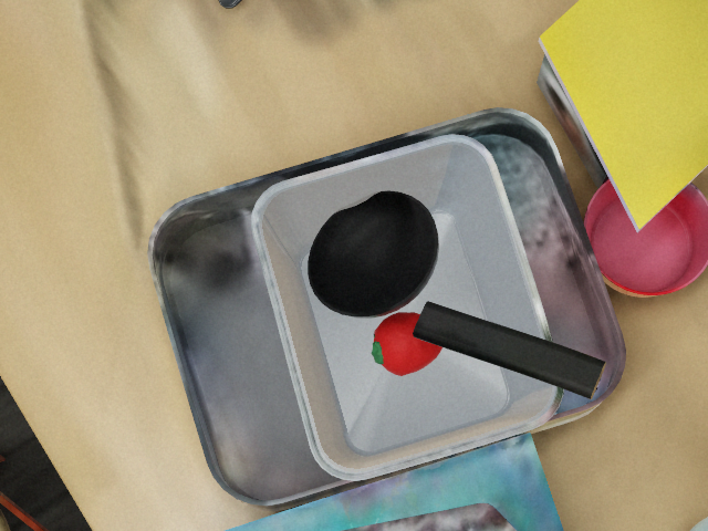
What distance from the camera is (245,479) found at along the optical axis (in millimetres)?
1195

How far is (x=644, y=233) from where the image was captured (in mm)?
1232

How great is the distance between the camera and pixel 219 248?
1.233m

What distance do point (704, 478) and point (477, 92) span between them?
1.052ft

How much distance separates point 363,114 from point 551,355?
0.843ft

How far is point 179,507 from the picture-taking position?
1.194 meters

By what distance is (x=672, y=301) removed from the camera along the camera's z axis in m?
1.224

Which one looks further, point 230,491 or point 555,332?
point 555,332

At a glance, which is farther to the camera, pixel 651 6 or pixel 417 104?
pixel 417 104

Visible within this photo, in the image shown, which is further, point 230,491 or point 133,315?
point 133,315

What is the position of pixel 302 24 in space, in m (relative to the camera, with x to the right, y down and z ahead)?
(-0.038, -0.178, 1.274)

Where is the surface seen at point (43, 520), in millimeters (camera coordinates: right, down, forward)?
(-393, 323, 2182)

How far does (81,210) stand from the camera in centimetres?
124.3

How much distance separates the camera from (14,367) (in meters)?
1.218

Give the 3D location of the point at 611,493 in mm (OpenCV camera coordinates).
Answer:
(178, 158, 1194)

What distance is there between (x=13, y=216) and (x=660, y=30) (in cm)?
47.6

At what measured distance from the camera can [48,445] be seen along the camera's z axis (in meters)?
1.205

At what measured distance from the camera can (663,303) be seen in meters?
1.224

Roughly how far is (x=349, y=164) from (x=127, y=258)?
193 mm

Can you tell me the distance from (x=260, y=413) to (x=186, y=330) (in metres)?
0.080

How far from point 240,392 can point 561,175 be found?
0.270 m
